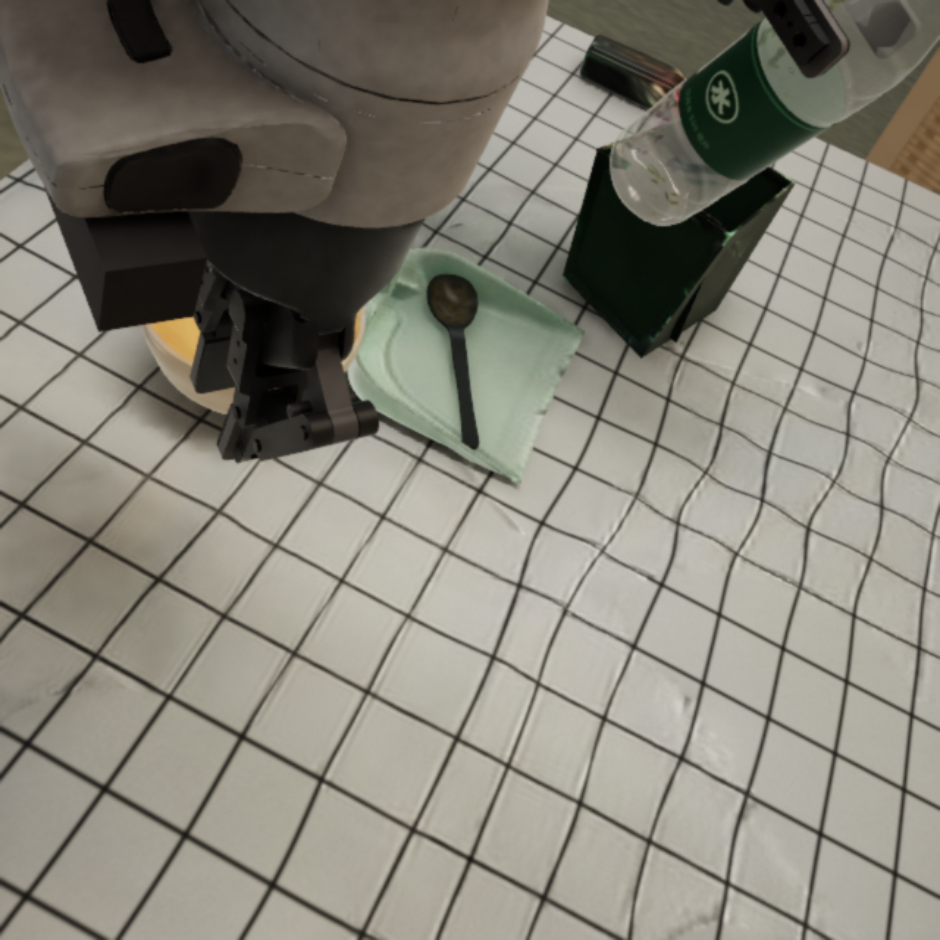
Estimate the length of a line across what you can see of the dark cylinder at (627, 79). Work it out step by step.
Physical size ≈ 4.4 cm
Edges: (620, 96), (641, 51)
Apparent size = √((641 − 620)² + (96 − 51)²) = 50 px
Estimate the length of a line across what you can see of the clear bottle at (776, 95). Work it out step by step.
Physical size ≈ 6.0 cm
Edges: (739, 36), (806, 142)
Apparent size = √((806 − 739)² + (142 − 36)²) = 125 px
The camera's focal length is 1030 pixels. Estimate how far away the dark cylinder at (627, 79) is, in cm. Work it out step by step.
Distance = focal length × physical size / apparent size = 1030 × 4.4 / 50 = 90.6 cm
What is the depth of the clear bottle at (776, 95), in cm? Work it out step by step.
Distance = focal length × physical size / apparent size = 1030 × 6.0 / 125 = 49.4 cm
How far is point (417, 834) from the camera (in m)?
0.450
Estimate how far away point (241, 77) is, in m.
0.240
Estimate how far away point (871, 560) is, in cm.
63.4
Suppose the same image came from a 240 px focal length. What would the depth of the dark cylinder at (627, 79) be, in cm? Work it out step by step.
Distance = focal length × physical size / apparent size = 240 × 4.4 / 50 = 21.1 cm
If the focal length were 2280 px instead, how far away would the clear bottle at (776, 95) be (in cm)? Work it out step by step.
Distance = focal length × physical size / apparent size = 2280 × 6.0 / 125 = 109.4 cm
